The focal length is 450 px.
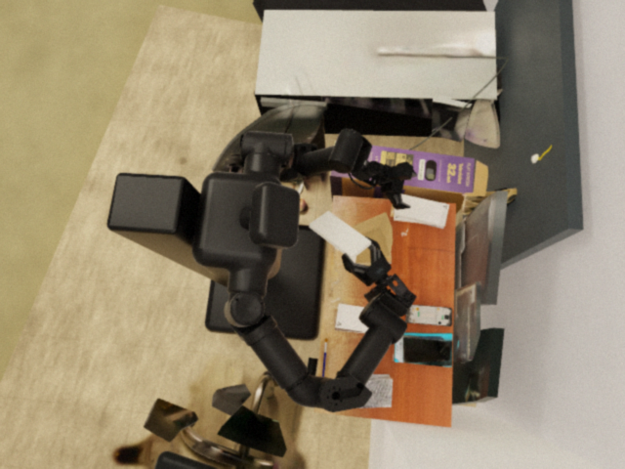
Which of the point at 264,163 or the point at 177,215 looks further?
the point at 264,163

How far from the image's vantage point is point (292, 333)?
7.083 feet

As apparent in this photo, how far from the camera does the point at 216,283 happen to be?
88.21 inches

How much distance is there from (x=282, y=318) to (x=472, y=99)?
4.233 ft

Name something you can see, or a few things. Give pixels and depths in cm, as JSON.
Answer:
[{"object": "white cabinet", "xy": [382, 60], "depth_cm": 190.6}, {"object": "opened phone chassis", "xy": [432, 315], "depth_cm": 157.9}, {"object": "black rectangular slab", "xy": [440, 348], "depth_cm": 149.6}, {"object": "white box", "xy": [349, 241], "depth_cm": 133.6}]

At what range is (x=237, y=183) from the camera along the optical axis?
1.160 metres

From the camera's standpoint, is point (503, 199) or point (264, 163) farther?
point (503, 199)

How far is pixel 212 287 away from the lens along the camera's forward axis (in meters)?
2.242

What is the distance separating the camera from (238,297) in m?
1.090

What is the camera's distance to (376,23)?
1.950 metres

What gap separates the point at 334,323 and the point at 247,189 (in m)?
0.652

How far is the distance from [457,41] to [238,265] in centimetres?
142.7

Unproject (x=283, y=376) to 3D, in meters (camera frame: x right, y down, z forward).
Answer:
(-0.071, 0.351, 1.111)

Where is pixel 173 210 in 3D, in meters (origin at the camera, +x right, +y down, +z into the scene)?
(-0.331, -0.057, 1.071)

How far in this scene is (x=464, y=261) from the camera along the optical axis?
1614mm

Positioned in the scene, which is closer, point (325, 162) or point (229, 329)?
point (325, 162)

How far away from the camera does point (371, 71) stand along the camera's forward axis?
1.896 meters

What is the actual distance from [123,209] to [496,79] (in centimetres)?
154.3
